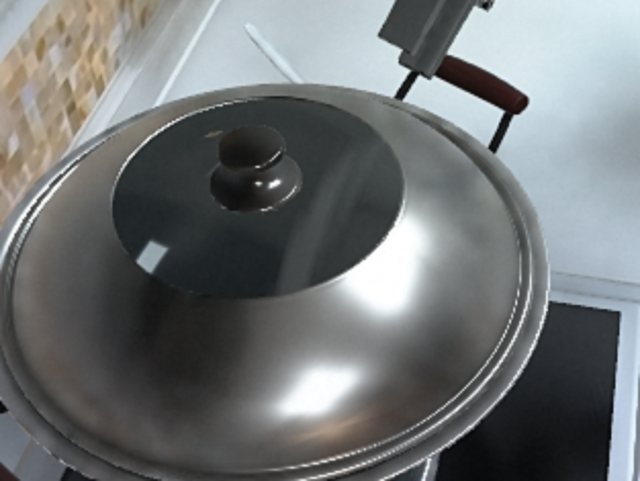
viewer distance to the pot lid at column 311, row 246 (cm): 65
estimated depth of the spot at column 544, row 3 (cm): 125
range to the spot at column 101, row 316 (cm): 65
range delta the spot at column 148, row 105 minus the spot at column 487, row 479 (cm): 34
the spot at column 84, row 5 distance from lens (cm): 100
camera-to-spot at column 48, row 416 distance (cm): 65
